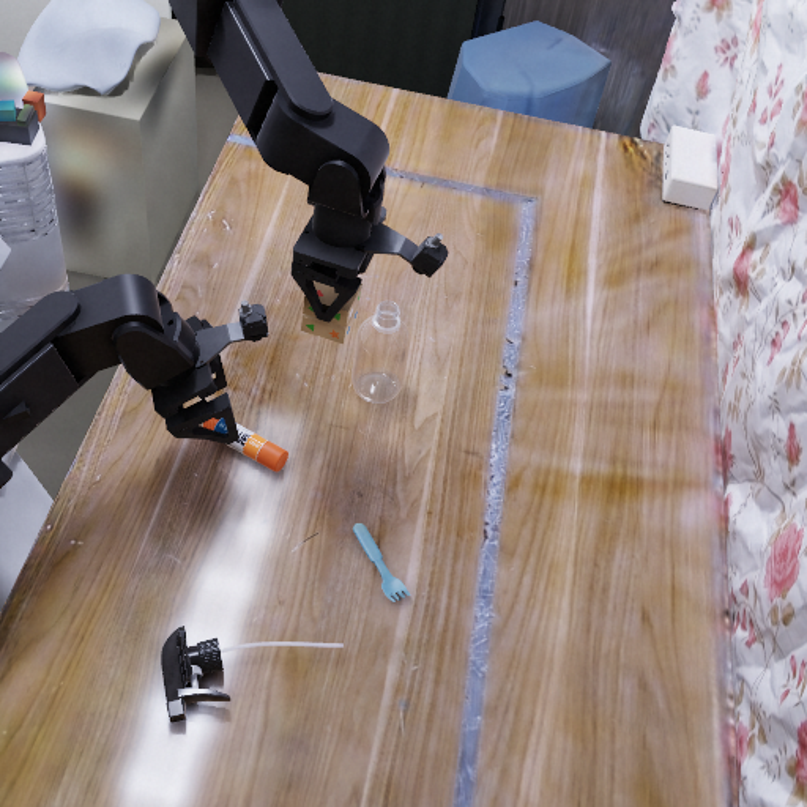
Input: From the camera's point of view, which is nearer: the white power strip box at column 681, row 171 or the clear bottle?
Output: the clear bottle
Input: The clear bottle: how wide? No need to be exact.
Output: 0.06 meters
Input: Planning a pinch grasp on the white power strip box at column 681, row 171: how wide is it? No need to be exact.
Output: 0.08 meters
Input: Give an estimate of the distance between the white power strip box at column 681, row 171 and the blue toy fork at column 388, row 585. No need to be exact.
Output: 0.84 meters
